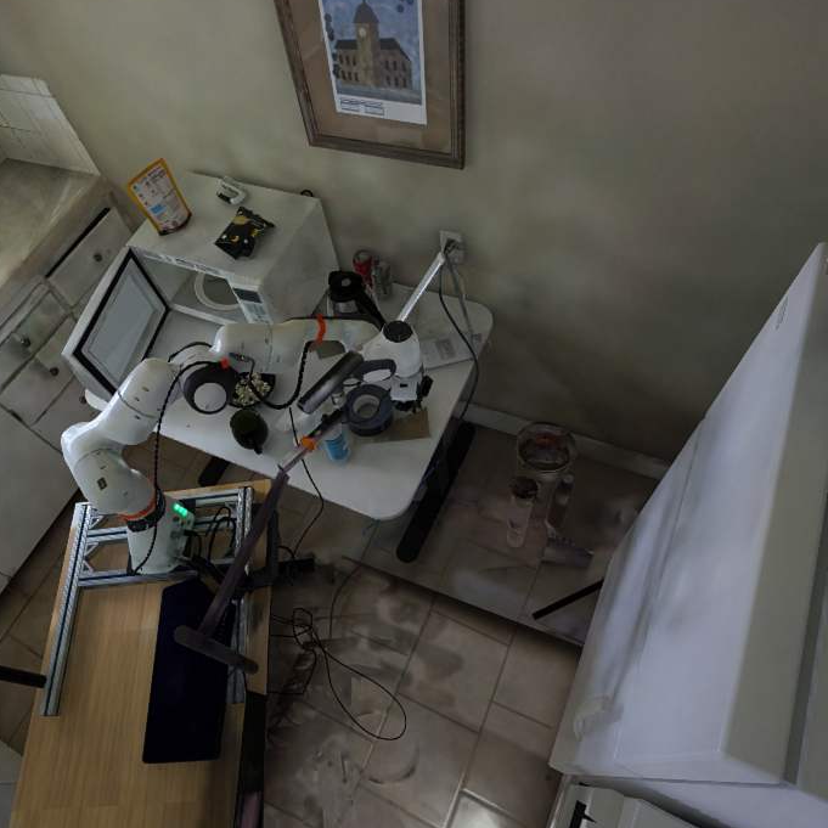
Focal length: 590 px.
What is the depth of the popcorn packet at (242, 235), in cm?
178.2
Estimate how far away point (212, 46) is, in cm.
153.0
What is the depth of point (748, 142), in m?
1.170
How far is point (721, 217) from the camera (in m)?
1.320
